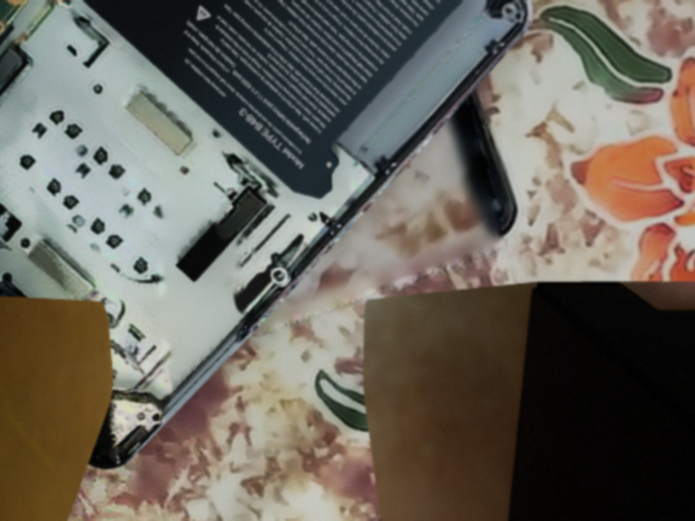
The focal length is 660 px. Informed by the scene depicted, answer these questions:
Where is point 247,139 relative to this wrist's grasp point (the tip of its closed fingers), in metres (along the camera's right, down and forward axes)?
(-0.016, -0.050, 0.119)

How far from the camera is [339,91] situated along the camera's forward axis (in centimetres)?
21.0

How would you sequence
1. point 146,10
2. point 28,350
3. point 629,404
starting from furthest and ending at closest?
1. point 146,10
2. point 28,350
3. point 629,404

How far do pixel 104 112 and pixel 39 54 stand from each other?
0.094ft

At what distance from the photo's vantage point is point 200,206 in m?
0.220

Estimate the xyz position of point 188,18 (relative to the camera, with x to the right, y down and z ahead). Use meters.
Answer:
(-0.050, -0.077, 0.207)

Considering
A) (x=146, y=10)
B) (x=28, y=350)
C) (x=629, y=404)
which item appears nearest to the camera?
(x=629, y=404)

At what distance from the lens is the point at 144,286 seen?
22.1 centimetres

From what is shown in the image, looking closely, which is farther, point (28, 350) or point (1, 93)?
point (1, 93)

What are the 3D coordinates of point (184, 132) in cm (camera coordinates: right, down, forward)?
(-5.4, -4.2, 21.5)

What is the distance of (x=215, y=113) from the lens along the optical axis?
20.9 centimetres

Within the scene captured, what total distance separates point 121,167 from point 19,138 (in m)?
0.036

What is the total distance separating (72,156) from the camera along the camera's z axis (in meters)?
0.217

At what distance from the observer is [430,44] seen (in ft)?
0.722

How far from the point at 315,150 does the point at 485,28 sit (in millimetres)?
70

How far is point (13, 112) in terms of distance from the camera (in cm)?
21.6

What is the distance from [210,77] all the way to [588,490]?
7.99 inches

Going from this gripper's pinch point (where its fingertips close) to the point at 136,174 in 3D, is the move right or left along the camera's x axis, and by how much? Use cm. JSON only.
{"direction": "left", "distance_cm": 5.5}

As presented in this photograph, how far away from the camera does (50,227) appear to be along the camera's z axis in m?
0.219

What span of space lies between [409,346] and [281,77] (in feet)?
0.548

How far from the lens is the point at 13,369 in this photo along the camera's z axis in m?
0.063

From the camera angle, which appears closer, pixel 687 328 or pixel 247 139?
pixel 687 328

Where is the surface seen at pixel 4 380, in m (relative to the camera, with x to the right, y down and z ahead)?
(-0.033, 0.011, 0.061)

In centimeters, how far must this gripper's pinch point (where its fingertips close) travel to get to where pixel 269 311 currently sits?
12.9

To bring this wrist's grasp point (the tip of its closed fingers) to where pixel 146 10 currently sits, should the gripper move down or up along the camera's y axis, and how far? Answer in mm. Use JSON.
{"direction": "up", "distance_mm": 91}

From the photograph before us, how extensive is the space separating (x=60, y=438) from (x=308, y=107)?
6.04 inches
